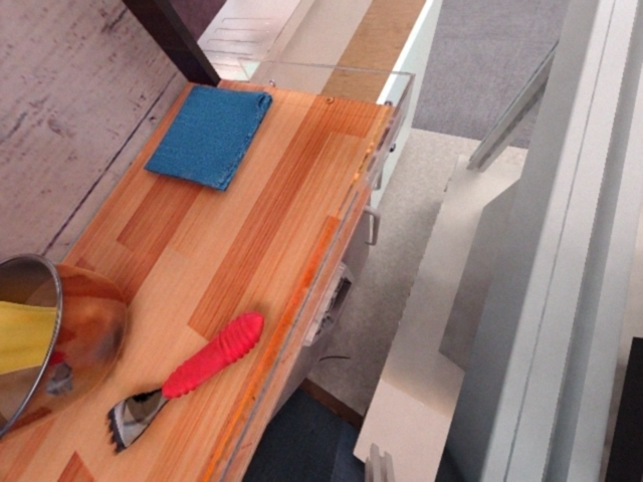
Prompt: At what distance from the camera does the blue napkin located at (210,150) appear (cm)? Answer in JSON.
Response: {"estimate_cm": 18.4}

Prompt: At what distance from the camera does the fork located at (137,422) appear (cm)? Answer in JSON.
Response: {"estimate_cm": 12.5}

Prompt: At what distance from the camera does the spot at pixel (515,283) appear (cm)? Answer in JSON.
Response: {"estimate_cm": 12.0}

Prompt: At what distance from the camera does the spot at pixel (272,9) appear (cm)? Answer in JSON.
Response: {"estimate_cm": 23.6}

